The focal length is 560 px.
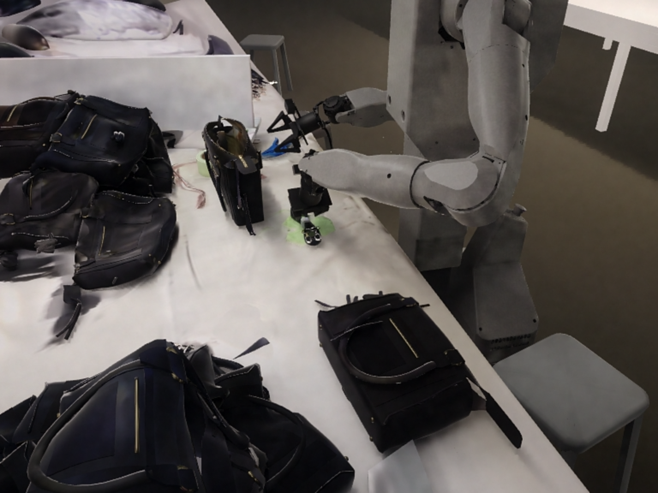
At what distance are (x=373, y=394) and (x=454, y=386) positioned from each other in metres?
0.135

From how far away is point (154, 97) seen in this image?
184.1 cm

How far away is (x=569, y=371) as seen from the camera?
4.795 feet

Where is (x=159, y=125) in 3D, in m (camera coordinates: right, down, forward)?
(-0.578, -0.414, 1.897)

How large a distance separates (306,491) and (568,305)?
1.900 metres

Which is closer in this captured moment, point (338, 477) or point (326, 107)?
point (338, 477)

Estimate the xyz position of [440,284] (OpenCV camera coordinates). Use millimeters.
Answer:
(358, 122, 1779)

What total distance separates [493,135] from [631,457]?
105.9 cm

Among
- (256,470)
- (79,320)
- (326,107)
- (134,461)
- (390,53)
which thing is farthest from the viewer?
(326,107)

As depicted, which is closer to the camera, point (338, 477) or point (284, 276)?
point (338, 477)

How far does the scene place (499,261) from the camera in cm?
179.8

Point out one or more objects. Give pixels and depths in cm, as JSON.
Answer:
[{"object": "black handbag", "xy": [234, 187], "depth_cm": 144.2}]

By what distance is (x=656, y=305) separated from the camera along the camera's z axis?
7.726 feet

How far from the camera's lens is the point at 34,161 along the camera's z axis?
145.8cm

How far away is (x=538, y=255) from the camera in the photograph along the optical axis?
8.748ft

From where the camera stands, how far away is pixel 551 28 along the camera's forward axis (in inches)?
52.83

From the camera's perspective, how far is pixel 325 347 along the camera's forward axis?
3.580ft

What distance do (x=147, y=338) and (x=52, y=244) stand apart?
398 mm
